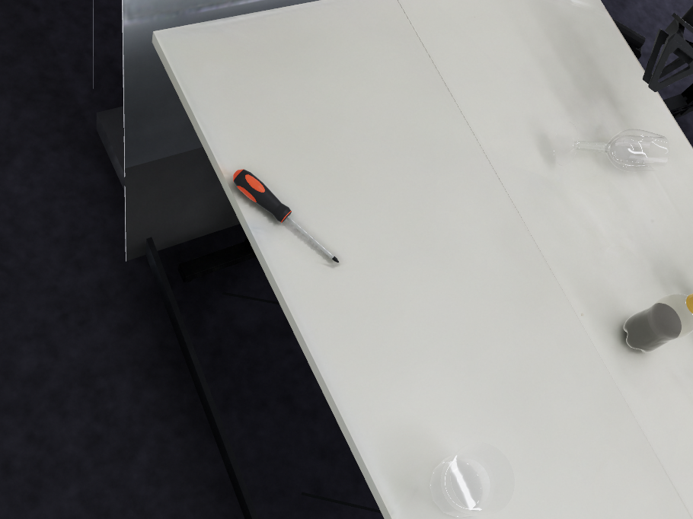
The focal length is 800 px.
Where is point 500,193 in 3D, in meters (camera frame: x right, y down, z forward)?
(0.234, -0.100, 1.200)

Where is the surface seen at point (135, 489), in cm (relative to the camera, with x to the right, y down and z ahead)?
(-41.8, 45.9, 160.0)

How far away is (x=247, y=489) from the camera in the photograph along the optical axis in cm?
159.0

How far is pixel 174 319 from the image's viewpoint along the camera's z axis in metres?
1.71

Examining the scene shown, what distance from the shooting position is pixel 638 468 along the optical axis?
108.0 centimetres

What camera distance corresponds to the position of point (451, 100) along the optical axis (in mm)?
1245

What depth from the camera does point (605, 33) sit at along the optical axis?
4.617 ft

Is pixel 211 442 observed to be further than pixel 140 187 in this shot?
Yes

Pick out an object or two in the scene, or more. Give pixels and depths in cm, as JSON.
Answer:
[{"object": "clear drinking glass", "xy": [474, 465], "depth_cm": 97.9}, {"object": "clear wine glass", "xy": [646, 159], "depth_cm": 123.9}, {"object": "bottle", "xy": [673, 313], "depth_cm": 105.7}]

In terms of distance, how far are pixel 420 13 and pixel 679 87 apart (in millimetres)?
1552

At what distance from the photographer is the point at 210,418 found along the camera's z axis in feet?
5.45

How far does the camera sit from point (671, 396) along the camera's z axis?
3.749ft

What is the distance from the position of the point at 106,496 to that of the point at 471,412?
2.862ft

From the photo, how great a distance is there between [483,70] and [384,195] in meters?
0.31

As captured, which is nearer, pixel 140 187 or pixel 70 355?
pixel 140 187

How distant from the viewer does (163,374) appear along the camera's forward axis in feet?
5.59

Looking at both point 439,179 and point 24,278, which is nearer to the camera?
point 439,179

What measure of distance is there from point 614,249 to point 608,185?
11.6 centimetres
